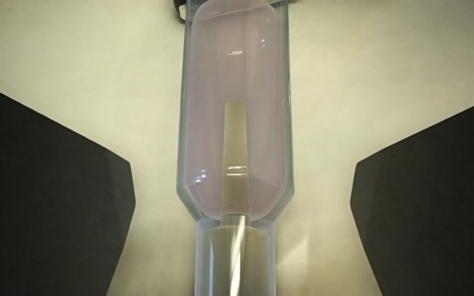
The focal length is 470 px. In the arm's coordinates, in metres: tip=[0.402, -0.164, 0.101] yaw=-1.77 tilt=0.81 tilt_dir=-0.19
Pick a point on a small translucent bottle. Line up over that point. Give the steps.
Small translucent bottle: at (249, 146)
Spot straight below the gripper: (242, 189)
Gap right in the image: about 0.002 m
Gap up in the image: about 0.011 m
Image right, in the arm's axes = (cos(yaw), sin(yaw)) = (cos(-1.77), sin(-1.77)) = (-0.198, -0.980)
Image up, in the arm's axes = (-sin(yaw), cos(yaw)) = (0.980, -0.198)
Move = gap right * image right + gap up * image up = 0.002 * (-0.198, -0.980) + 0.011 * (0.980, -0.198) = (0.010, -0.004) m
Target = tip + move = (0.402, -0.164) + (0.010, -0.004) = (0.412, -0.168) m
Length of the move = sqrt(0.010^2 + (-0.004)^2) = 0.011 m
Lined up to begin with (within 0.02 m)? 0.011 < 0.02, so yes
